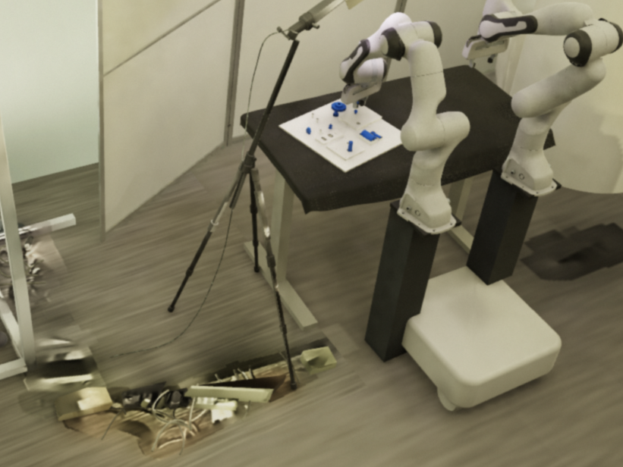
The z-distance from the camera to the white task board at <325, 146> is 3.44 m.
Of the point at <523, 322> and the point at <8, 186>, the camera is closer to the point at <8, 186>.
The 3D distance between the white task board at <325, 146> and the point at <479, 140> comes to 0.65 m.
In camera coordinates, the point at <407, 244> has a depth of 3.20 m.
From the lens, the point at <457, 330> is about 3.48 m away.
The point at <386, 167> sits 3.38 m from the camera.
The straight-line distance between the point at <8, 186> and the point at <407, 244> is 1.41 m.
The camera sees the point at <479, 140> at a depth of 3.58 m.
